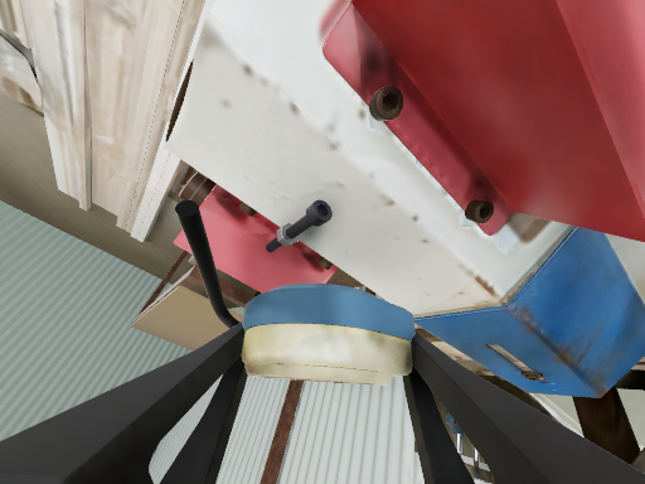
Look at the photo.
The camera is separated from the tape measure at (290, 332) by 8 centimetres.
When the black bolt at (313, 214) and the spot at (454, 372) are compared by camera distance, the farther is the black bolt at (313, 214).
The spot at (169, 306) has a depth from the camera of 121 centimetres.
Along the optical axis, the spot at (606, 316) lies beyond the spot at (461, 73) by 10 centimetres.
